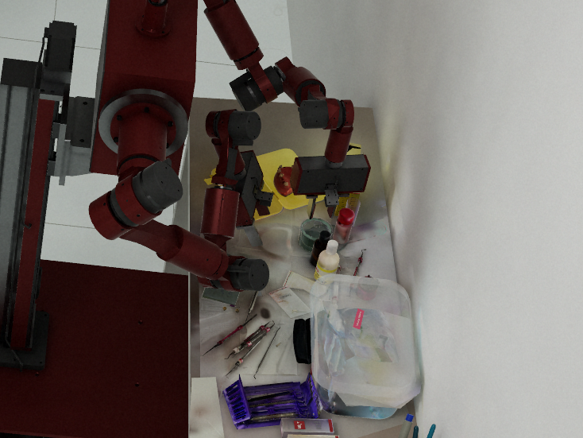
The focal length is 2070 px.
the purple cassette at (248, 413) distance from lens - 4.15 meters
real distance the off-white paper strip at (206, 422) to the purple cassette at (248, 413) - 0.09 meters
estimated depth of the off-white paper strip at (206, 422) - 4.16 meters
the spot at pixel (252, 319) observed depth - 4.39 meters
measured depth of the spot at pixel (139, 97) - 4.00 meters
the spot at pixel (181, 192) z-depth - 3.90 meters
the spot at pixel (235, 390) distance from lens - 4.19 meters
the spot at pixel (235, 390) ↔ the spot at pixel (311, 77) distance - 0.71 meters
